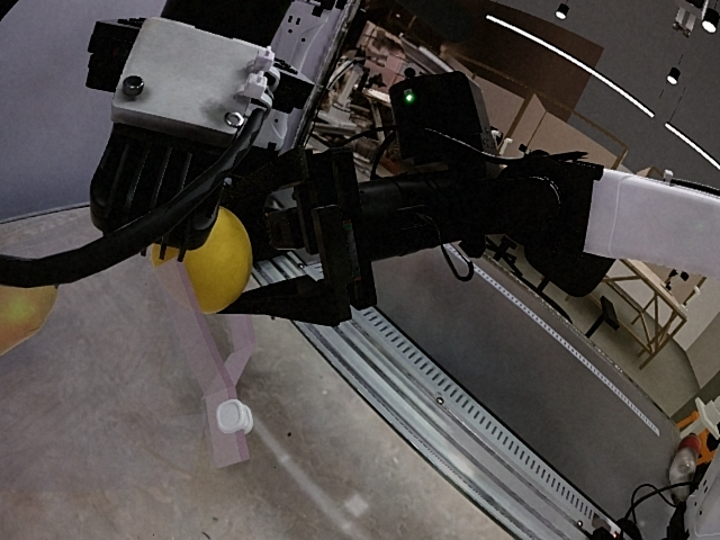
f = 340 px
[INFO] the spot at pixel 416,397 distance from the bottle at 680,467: 616 mm
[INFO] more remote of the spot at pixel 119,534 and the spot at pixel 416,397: the spot at pixel 416,397
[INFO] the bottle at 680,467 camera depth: 363 mm
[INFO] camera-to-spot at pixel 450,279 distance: 657 mm
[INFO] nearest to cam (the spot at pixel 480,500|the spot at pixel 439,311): the spot at pixel 480,500
